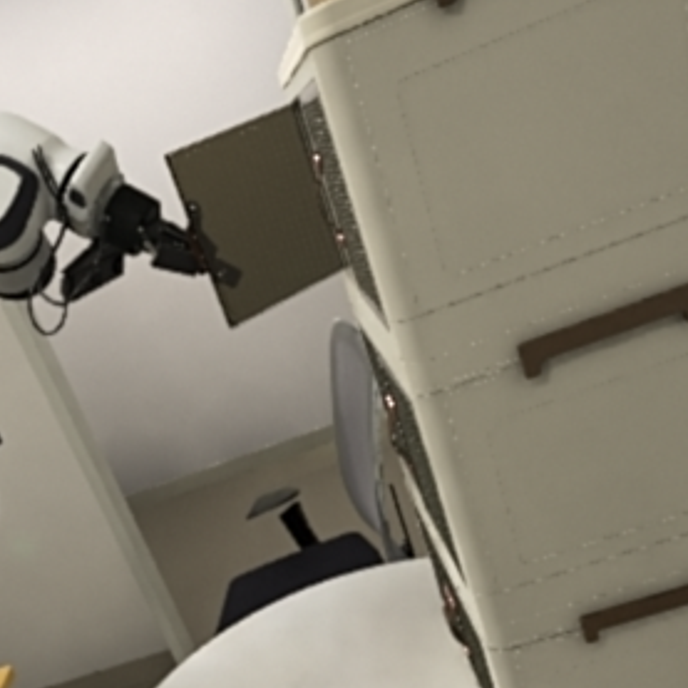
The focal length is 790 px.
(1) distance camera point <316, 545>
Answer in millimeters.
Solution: 2069mm.
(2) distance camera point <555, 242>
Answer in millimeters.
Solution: 653mm.
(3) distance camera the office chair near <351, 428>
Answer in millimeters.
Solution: 1873mm.
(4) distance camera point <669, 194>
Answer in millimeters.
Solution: 656mm.
